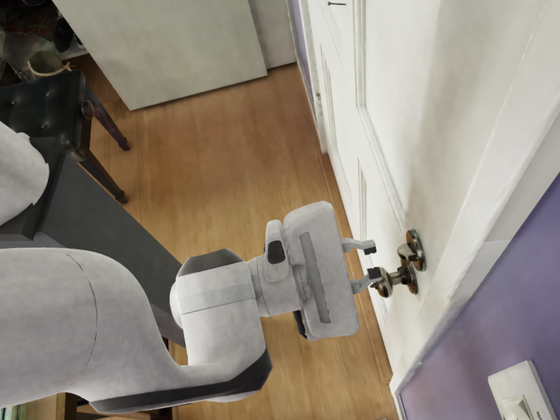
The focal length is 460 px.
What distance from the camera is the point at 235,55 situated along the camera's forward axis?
2.064 m

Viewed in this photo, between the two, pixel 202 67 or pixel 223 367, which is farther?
pixel 202 67

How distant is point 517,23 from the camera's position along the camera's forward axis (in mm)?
258

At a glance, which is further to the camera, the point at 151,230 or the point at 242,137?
the point at 242,137

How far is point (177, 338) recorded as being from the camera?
1445 mm

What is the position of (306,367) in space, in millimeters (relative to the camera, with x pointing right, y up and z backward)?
(93, -541, -1592)

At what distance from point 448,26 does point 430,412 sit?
818 mm

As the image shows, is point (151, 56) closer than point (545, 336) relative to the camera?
No

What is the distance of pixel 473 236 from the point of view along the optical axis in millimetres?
361

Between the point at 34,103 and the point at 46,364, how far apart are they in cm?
166.3

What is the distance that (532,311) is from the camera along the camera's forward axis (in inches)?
13.35

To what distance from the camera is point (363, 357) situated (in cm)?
157.6

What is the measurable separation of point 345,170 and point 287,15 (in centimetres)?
81.0

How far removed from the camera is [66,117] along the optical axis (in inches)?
64.51

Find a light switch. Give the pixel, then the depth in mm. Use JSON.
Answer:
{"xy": [524, 380], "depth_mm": 366}

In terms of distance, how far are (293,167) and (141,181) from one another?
683mm

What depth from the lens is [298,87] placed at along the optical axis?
7.061 ft

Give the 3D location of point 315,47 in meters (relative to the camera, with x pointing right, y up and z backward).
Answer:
(0.106, 0.491, -1.395)
